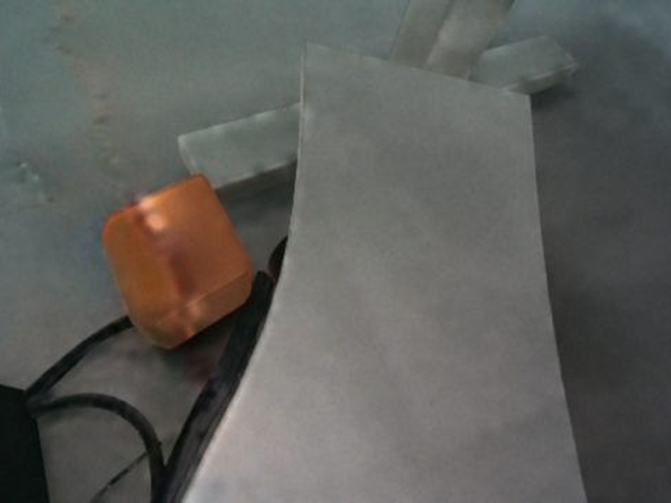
Q: What's nearer the camera in this picture, the spot at pixel (612, 50) or the orange box at pixel (157, 242)?
A: The orange box at pixel (157, 242)
Q: Which one is more distant from the lens: the spot at pixel (73, 37) or the spot at pixel (136, 252)?
A: The spot at pixel (73, 37)
Q: What distance separates the spot at pixel (397, 60) from the camera? No need to be exact.
A: 37 centimeters
Q: Between the spot at pixel (136, 252) and the spot at pixel (73, 37), what's the distance? No need to be exact.
A: 33 centimeters
Q: Let me know the depth of the spot at pixel (95, 192). No need to be exact.
A: 31 centimeters
Q: What's the z-distance of the spot at pixel (243, 179) from the camera? No need to be exact.
A: 31 centimeters
Q: How much distance separates the camera from the spot at pixel (628, 193)? No need to be exact.
A: 45 centimeters
Q: how far the orange box at pixel (157, 242) from the spot at pixel (243, 179)
No need to be exact.
A: 10 centimeters
